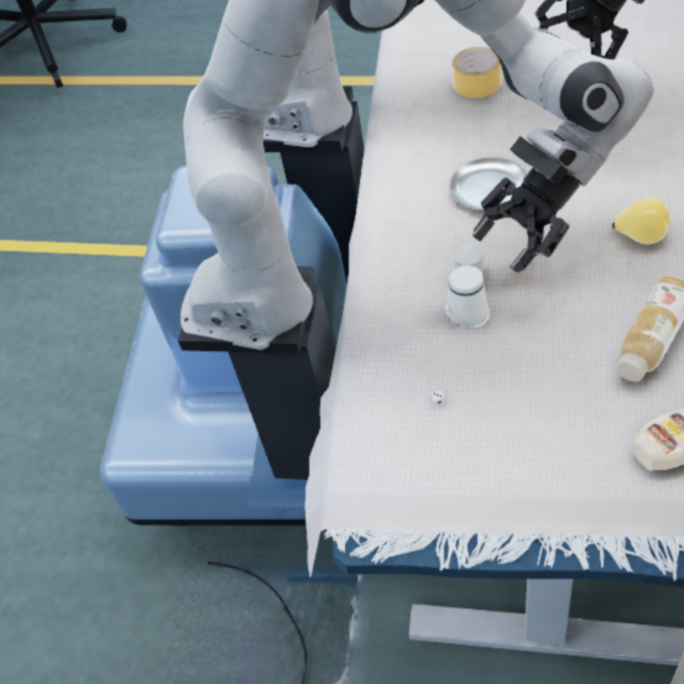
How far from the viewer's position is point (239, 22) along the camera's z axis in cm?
115.9

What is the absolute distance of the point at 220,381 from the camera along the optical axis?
2.007 m

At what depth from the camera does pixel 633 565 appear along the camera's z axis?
4.077 feet

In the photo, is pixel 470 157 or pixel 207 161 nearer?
pixel 207 161

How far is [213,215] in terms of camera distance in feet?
4.154

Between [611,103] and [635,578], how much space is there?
659 millimetres

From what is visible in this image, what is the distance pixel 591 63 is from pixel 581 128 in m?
0.100

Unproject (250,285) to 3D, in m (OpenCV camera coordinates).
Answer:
(-0.143, -0.088, 1.475)

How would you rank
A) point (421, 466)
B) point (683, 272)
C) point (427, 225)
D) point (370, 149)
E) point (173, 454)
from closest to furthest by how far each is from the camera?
point (421, 466), point (683, 272), point (427, 225), point (370, 149), point (173, 454)

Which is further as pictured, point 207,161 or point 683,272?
point 683,272

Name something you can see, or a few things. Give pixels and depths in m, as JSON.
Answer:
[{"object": "white cup", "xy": [470, 309], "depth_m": 1.504}, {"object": "juice bottle", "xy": [654, 344], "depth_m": 1.390}, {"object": "yellow pear", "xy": [637, 217], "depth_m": 1.550}, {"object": "yellow tape roll", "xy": [478, 62], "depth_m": 1.929}]

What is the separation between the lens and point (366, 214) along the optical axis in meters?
1.728

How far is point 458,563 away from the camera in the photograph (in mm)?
1278

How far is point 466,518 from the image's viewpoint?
51.87 inches

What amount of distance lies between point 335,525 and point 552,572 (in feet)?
0.997

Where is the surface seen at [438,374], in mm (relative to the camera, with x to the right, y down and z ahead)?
(151, 50, 1481)

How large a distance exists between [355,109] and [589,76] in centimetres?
69.2

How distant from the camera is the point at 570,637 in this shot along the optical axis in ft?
6.332
